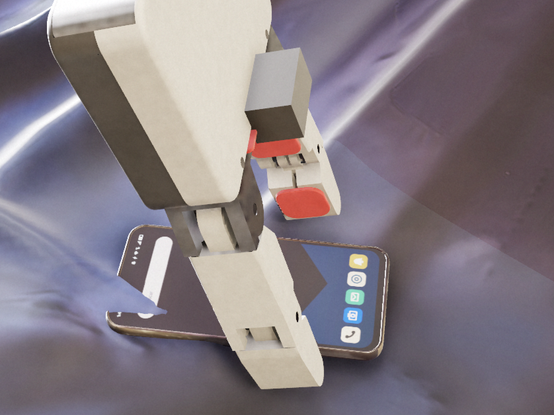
distance from camera to pixel (170, 155) (centimeters) = 42
line length pixel (467, 319) to pixel (214, 96) (centimeters) = 27
farther of pixel (184, 121) and pixel (349, 115) = pixel (349, 115)
distance from camera to pixel (467, 319) (centimeters) = 62
camera range to pixel (56, 385) (centimeters) = 58
foreground pick, pixel (15, 78) vs pixel (214, 96) = pixel (214, 96)
